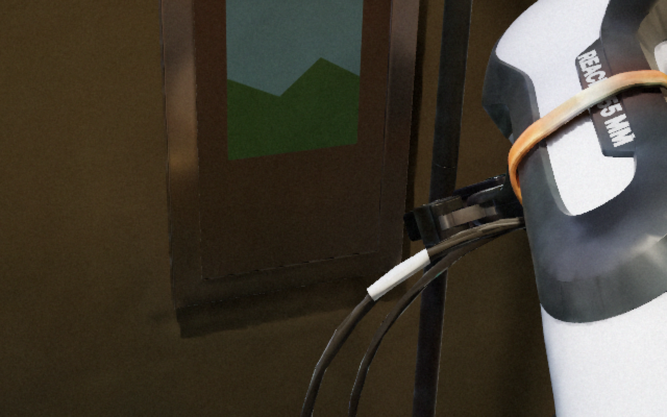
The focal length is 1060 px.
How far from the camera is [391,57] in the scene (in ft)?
2.900

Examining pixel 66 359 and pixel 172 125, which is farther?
pixel 66 359

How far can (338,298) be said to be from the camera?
100.3 centimetres

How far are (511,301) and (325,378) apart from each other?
20.7 centimetres

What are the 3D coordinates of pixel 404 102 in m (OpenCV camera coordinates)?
(0.061, -0.091, 0.908)

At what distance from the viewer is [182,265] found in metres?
0.901

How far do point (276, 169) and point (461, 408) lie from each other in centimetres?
38.3

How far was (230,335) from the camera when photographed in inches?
38.50

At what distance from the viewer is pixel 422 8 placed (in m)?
0.899

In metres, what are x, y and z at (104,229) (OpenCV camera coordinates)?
(-0.191, 0.018, 0.885)

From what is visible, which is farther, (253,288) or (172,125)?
(253,288)

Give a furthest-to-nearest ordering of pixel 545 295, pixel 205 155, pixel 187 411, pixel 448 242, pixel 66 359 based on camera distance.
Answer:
pixel 187 411 → pixel 66 359 → pixel 205 155 → pixel 448 242 → pixel 545 295

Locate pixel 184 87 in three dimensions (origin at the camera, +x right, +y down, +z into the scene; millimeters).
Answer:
(-117, -95, 830)

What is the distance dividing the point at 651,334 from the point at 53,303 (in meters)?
0.689

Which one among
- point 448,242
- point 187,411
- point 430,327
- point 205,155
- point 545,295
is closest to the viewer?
point 545,295

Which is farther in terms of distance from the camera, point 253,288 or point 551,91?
point 253,288

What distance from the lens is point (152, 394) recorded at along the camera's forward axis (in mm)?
976

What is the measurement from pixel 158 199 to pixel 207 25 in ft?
0.527

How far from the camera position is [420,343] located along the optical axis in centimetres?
80.8

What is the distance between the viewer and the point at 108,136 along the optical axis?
85.0 cm

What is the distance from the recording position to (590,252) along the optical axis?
312 mm

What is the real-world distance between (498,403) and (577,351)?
856mm

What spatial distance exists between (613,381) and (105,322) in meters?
0.691
